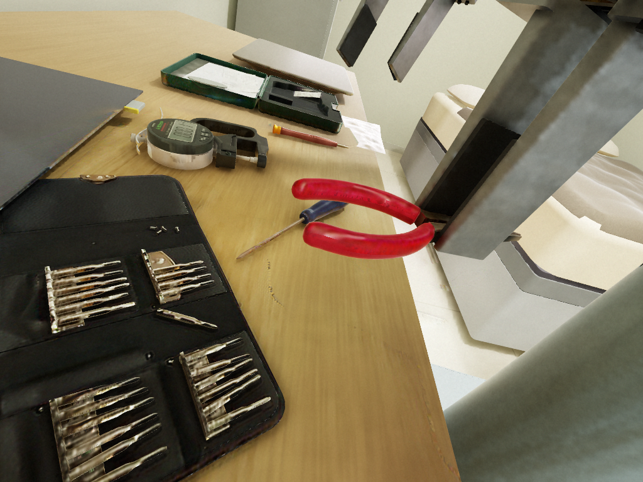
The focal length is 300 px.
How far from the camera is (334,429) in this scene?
0.142 m

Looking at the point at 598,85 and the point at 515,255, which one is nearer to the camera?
the point at 598,85

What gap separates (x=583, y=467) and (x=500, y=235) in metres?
0.315

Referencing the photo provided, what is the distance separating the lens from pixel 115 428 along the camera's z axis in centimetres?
11.3

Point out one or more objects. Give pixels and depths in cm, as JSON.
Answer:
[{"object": "red precision screwdriver", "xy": [280, 131], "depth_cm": 39.6}, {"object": "blue screwdriver", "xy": [320, 208], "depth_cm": 26.5}, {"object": "green open carrying case", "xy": [320, 111], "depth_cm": 52.3}, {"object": "red handled pliers", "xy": [397, 242], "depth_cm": 11.6}, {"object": "dark grey digital thickness gauge", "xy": [199, 141], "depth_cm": 26.9}]

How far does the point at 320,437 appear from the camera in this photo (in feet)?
0.451

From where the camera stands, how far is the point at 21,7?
1.639ft

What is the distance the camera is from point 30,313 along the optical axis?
0.139 meters

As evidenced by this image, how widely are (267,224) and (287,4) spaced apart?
1.600 metres

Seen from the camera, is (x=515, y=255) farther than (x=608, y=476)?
Yes

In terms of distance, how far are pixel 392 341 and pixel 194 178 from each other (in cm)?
21.1

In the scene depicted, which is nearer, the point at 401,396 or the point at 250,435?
the point at 250,435

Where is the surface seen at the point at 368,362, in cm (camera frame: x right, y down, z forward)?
(2.8, 7.1, 17.5)

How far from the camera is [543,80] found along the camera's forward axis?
4.69 inches

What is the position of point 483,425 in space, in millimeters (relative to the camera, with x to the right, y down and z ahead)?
(203, 232, 379)

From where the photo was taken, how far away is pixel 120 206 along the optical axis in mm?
204

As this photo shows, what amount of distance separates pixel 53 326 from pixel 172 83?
390 millimetres

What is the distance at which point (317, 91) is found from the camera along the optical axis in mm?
584
